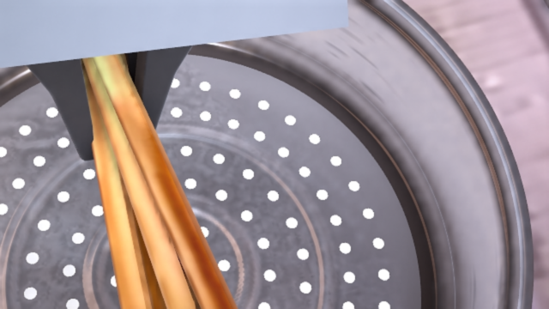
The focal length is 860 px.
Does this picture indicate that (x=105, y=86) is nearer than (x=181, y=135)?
Yes

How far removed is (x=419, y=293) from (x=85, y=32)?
14.52 inches

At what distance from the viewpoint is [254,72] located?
485 millimetres

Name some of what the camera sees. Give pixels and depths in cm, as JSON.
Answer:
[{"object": "chopstick", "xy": [205, 266], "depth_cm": 18.8}]

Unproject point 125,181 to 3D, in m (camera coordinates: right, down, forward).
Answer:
(-0.036, 0.006, 0.206)

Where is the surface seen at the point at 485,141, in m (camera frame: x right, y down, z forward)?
(0.096, -0.006, 0.392)

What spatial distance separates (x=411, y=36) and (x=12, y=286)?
8.89 inches

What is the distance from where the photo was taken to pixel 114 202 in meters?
0.208

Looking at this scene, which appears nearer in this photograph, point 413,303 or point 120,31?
point 120,31

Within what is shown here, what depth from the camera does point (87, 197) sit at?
0.440 metres

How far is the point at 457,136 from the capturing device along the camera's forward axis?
16.07 inches

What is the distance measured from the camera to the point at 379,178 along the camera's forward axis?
46.8cm

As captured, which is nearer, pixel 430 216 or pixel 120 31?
pixel 120 31

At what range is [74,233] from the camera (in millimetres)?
431

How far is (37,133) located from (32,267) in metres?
0.073

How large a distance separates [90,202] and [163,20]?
1.155 feet

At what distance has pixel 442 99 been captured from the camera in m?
0.410

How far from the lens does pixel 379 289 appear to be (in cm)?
44.0
